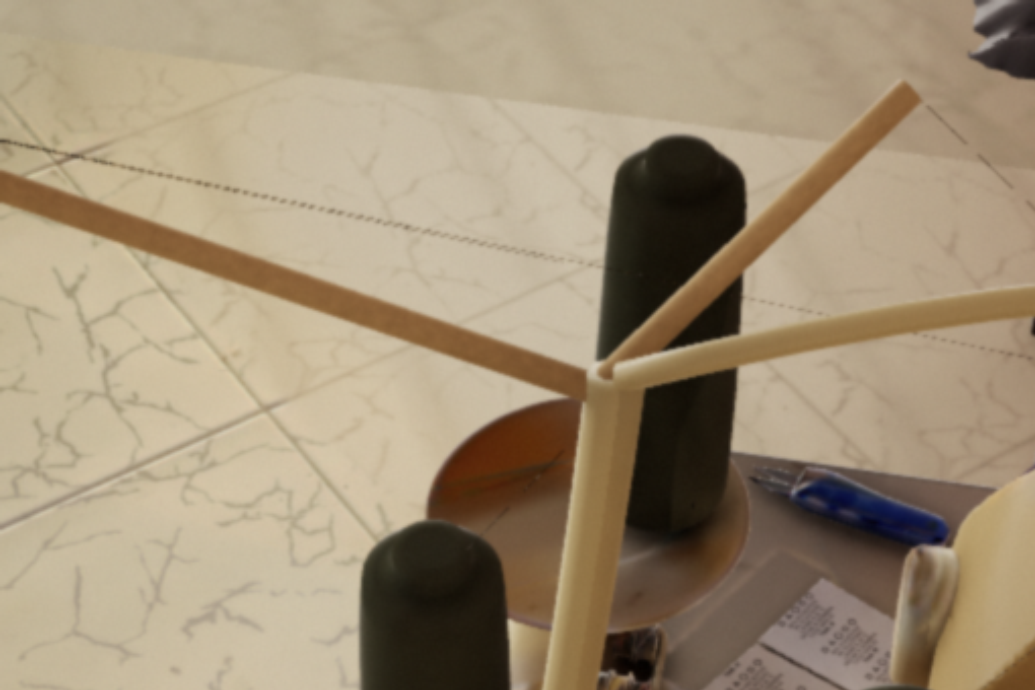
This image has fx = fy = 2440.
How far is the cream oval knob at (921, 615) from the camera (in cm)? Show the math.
Physical span ≈ 2.2 cm
Edge pixels: (897, 611), (947, 620)
Apparent span = √((947 - 897)² + (620 - 611)²) = 51 px
Depth = focal length · physical span / apparent span = 2440 · 2.2 / 51 = 105.3 cm
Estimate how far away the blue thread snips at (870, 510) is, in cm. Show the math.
Physical span ≈ 11.0 cm
Edge pixels: (752, 466), (947, 539)
Apparent span = √((947 - 752)² + (539 - 466)²) = 208 px
Depth = focal length · physical span / apparent span = 2440 · 11.0 / 208 = 129.0 cm
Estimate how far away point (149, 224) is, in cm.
59.4
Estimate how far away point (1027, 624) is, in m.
0.984
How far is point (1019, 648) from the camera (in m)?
0.979
